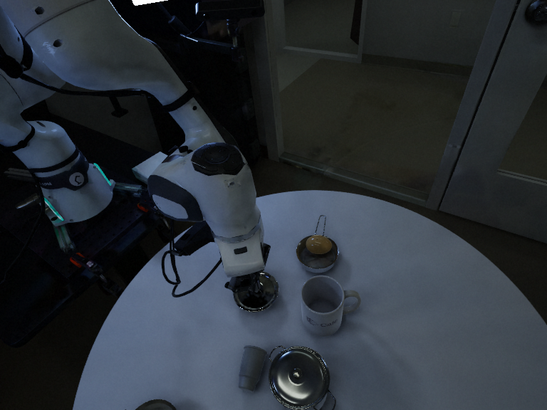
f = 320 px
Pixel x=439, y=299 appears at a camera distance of 67 centimeters.
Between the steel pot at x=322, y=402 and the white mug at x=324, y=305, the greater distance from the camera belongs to the white mug.
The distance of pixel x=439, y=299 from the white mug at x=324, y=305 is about 24 centimeters.
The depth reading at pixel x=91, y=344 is 144 centimeters.
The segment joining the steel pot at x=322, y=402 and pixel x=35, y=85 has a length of 80 centimeters.
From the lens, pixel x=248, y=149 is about 205 centimeters away.
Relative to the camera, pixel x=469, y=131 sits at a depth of 144 centimeters.
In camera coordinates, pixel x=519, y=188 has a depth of 148 centimeters.
